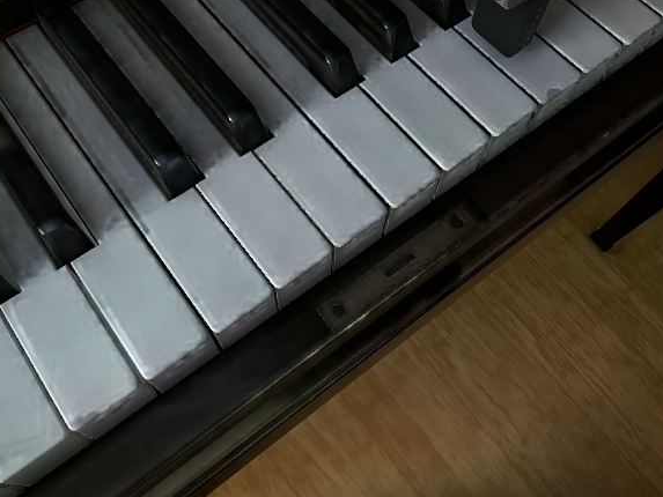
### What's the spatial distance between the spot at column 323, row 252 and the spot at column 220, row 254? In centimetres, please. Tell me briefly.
My estimate is 3.3 centimetres.

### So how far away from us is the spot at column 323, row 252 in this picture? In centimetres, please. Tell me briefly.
Close to 19.4 centimetres.

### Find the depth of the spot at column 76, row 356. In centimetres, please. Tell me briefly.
Roughly 17.9 centimetres from the viewpoint.

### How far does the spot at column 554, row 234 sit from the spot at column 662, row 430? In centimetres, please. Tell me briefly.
I get 34.3 centimetres.

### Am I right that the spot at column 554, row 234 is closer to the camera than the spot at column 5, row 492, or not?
no

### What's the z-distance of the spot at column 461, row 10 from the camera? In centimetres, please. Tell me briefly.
Depth: 23.5 centimetres.

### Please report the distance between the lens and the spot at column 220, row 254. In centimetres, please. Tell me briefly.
19.4 centimetres or so.

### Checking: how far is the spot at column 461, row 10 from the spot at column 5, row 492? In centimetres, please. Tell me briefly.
Looks like 22.7 centimetres.

